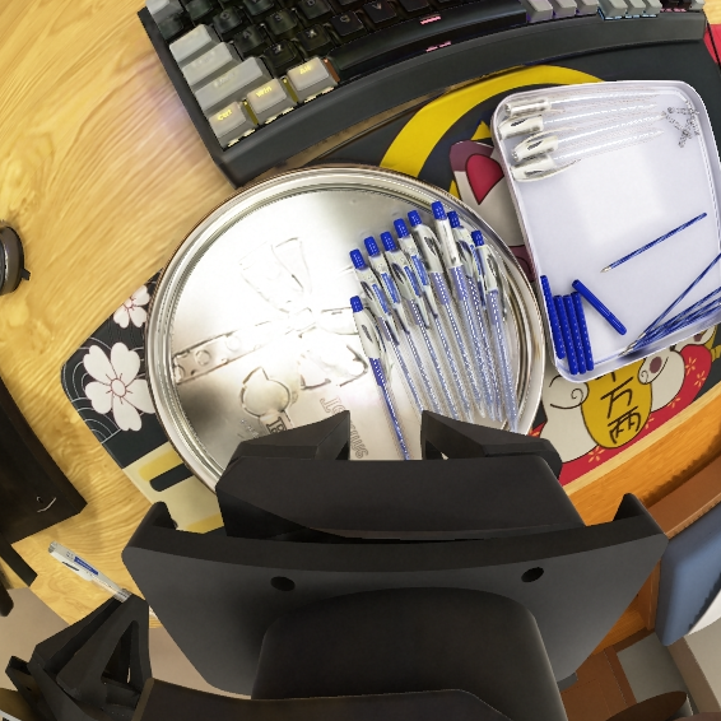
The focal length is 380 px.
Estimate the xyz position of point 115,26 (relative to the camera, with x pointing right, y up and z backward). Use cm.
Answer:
(-17.6, 23.8, -15.4)

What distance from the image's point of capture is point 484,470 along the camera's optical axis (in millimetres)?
72

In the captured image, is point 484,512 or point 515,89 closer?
point 484,512

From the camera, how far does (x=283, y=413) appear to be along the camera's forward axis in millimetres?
246

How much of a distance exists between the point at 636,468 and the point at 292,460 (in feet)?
5.20

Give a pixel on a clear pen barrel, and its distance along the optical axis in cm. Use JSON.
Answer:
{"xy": [635, 138], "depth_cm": 16.4}

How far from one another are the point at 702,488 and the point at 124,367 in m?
1.79

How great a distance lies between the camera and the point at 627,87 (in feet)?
0.52

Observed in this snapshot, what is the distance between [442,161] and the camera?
0.629 feet

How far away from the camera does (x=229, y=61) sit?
0.15m

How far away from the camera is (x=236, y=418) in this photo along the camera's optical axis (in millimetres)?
249

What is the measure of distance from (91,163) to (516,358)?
1.044ft

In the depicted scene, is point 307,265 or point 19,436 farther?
point 19,436

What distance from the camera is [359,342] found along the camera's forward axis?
228mm

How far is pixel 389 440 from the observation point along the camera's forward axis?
25.1cm

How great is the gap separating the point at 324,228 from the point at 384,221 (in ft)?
0.11

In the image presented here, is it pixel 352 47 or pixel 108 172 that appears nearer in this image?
pixel 352 47

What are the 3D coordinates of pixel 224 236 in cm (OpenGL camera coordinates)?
(-8.0, 7.3, -20.7)
